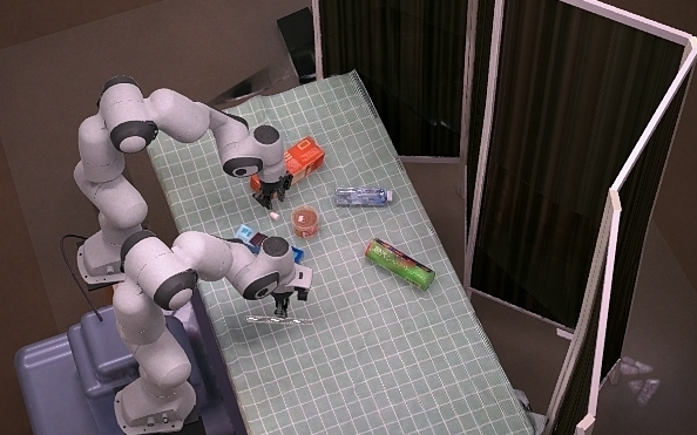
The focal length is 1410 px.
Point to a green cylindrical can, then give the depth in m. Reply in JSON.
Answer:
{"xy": [401, 260], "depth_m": 4.033}

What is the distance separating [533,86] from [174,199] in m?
1.205

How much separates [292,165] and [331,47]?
436 mm

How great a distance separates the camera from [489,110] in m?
3.820

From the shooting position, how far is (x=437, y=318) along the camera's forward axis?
400.4 cm

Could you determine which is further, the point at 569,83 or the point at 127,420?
the point at 127,420

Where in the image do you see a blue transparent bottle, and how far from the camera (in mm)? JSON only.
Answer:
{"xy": [345, 196], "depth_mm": 4177}

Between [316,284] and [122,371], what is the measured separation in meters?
0.605

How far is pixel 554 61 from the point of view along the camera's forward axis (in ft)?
11.567

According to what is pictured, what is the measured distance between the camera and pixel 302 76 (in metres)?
5.350

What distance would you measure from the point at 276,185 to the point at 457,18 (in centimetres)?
80.2

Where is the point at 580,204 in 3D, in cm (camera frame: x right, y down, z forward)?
(65.3, -3.6, 396.7)

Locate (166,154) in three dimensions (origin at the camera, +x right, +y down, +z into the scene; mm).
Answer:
(-563, -196, 4335)

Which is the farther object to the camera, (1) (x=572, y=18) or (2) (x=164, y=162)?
(2) (x=164, y=162)

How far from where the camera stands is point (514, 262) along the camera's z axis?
436.4cm

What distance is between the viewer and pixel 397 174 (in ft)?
14.022

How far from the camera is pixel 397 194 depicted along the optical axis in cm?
423.3

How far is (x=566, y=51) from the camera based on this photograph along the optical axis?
347.3cm

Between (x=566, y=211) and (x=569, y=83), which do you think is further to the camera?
(x=566, y=211)

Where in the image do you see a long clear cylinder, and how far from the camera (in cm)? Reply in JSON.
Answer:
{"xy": [251, 320], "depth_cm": 399.9}
